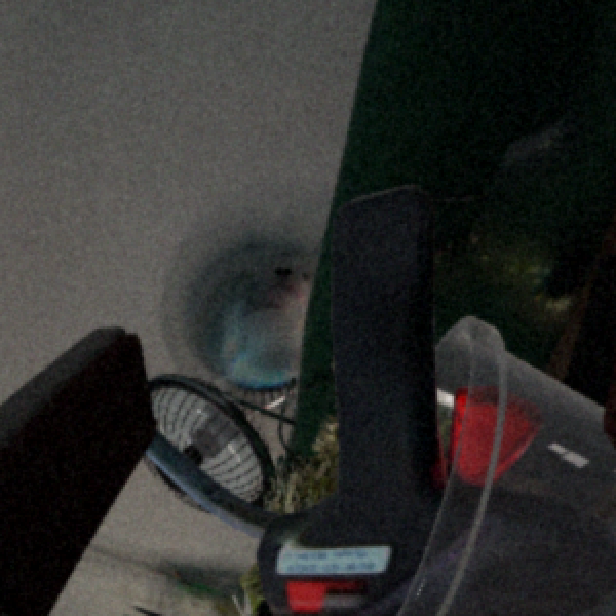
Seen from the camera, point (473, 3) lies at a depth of 22 centimetres.
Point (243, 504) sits 17 centimetres from the camera.
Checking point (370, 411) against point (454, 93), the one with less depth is point (370, 411).
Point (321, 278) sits 31 centimetres from the camera.
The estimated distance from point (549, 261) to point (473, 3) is 14 centimetres.
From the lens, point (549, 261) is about 26 centimetres away.
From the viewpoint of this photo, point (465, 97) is 24 centimetres away.
